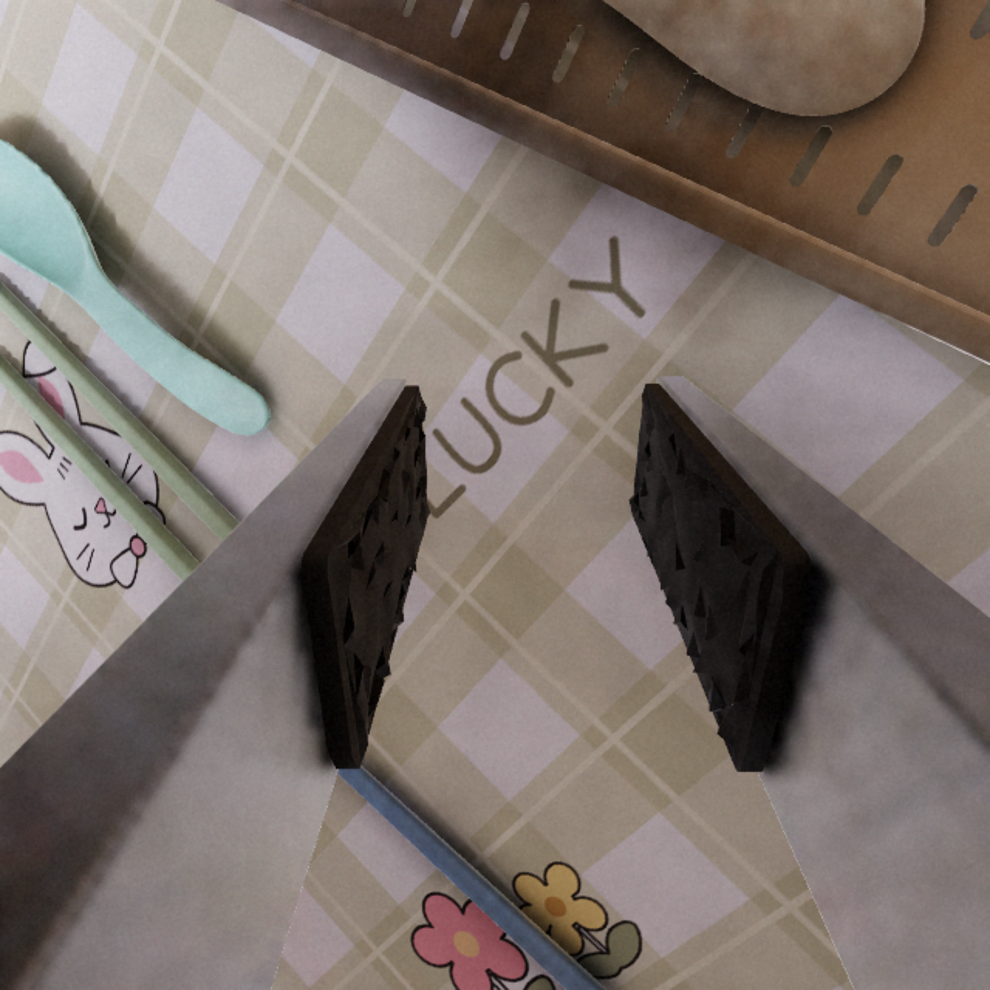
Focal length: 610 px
Which way and how far, horizontally and vertically, to line the fingers up with the blue chopstick near x=512, y=922? Reply in plain English. Answer: Translate 0.1 cm left and 16.6 cm down.
Forward gap along the approach axis between gripper tips and the green chopstick near x=187, y=560? Reply in plain English. Answer: Approximately 9.5 cm.
What's the distance from my viewpoint to the blue chopstick near x=512, y=922? Reply in plain English. Answer: Its depth is about 19.0 cm.
Can you see if the surface at x=826, y=362 is left of the fingertips? Answer: nope
Please report the distance between the fingertips and the teal spoon near x=31, y=238. Reply in plain English. Answer: 22.8 cm in a straight line.
Guess how far the surface at x=826, y=362 is from the lens. Reply in plain English. Answer: 14.2 cm or so.
